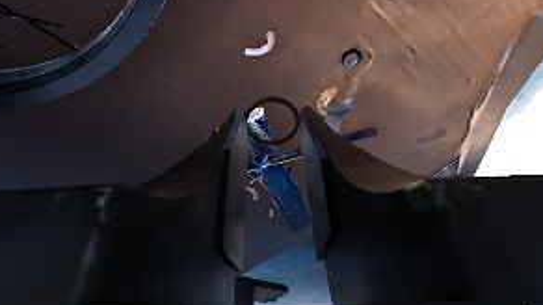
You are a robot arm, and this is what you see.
**Measured only along the gripper's pointing direction, how far away from the fingertips is the thin metal bar at pixel [270, 160] (centimetres)?**
3 centimeters

